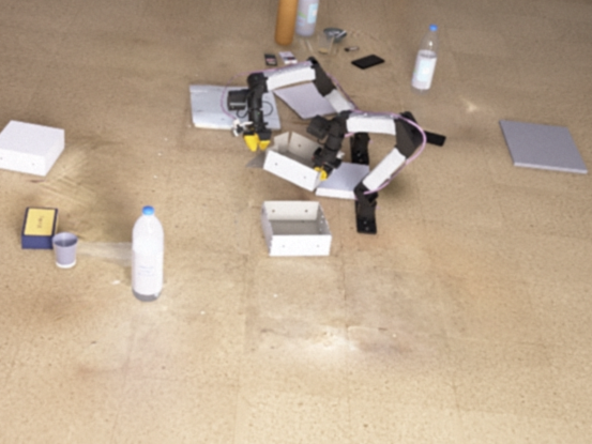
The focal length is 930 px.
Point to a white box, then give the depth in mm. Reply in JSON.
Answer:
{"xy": [21, 150], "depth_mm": 3240}

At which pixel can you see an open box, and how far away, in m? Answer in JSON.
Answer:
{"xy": [309, 238], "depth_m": 3.042}

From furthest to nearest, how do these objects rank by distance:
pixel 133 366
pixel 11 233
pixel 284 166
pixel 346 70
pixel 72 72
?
pixel 346 70
pixel 72 72
pixel 284 166
pixel 11 233
pixel 133 366

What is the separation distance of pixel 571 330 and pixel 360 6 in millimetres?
2558

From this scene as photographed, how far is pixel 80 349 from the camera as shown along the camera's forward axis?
258.7 cm

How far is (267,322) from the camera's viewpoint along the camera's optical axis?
2.780 meters

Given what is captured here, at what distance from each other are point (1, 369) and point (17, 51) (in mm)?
1962

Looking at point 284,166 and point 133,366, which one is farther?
point 284,166

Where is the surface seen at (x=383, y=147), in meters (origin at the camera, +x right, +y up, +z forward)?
(0.351, 0.300, 3.743)

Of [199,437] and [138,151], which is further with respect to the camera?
[138,151]

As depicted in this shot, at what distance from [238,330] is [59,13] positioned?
7.656 ft

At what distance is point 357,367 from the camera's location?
2671 millimetres

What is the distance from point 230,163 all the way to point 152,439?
1.380 m

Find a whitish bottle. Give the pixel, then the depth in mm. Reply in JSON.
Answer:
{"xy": [312, 2], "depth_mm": 4435}

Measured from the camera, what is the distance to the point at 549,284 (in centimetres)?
312.2

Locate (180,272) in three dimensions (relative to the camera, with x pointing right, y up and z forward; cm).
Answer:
(-36.3, -15.8, 292.3)

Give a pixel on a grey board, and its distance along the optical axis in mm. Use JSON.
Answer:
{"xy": [557, 153], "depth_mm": 3849}

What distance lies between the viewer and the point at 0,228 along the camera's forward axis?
117.72 inches

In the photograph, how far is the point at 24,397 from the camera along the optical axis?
2.416 m

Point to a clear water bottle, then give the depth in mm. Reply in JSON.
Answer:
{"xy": [145, 234], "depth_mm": 2633}

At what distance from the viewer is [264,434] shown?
2.419 meters

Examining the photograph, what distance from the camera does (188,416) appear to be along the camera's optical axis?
7.991 ft
